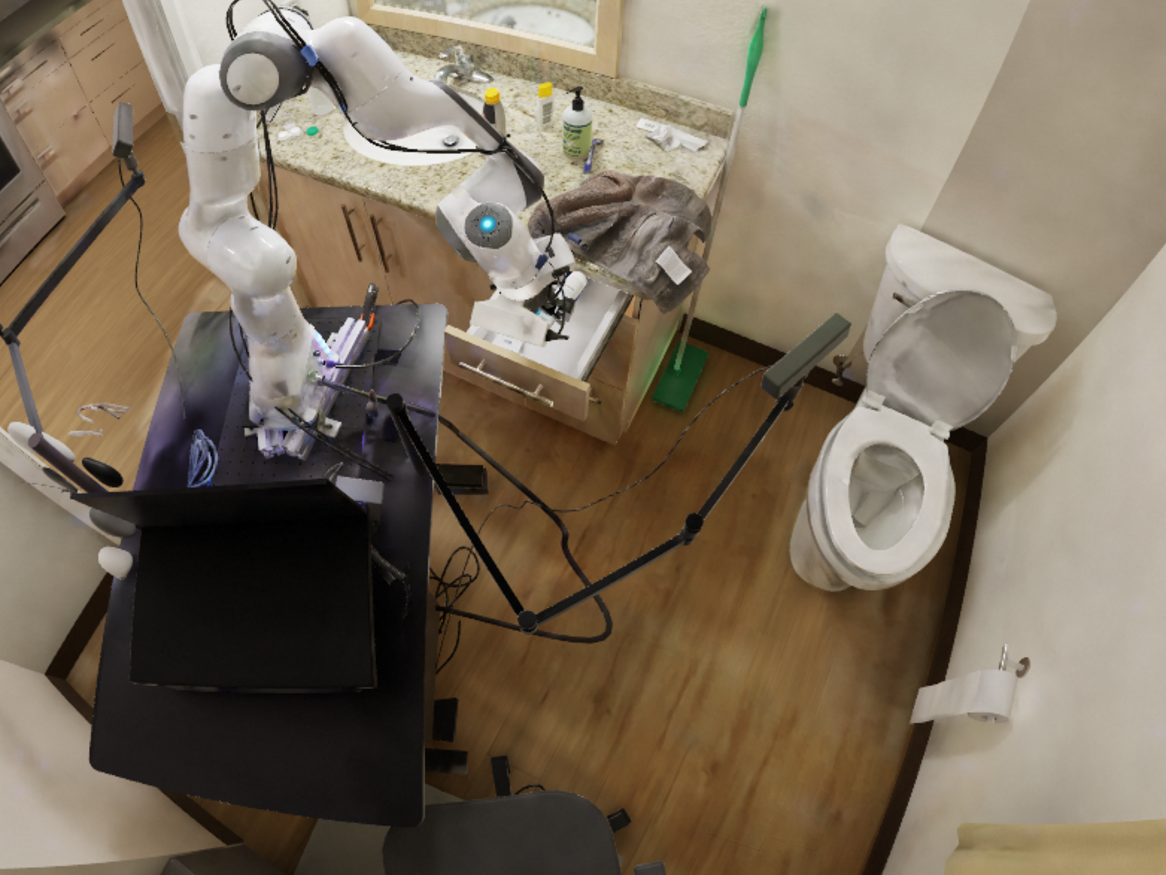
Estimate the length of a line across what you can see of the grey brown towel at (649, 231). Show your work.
Actual size ≈ 31.2 cm
Endpoints: (581, 184), (708, 272)
Size in pixels = √((708 - 581)² + (272 - 184)²) = 155 px
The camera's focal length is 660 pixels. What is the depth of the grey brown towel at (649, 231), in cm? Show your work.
Distance from the camera = focal length · actual size / size in pixels = 660 · 31.2 / 155 = 132.9 cm
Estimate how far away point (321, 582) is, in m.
0.90
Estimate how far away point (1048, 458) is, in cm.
144.9
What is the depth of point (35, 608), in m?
1.32
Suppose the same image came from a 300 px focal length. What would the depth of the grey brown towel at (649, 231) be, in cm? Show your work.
Distance from the camera = focal length · actual size / size in pixels = 300 · 31.2 / 155 = 60.4 cm
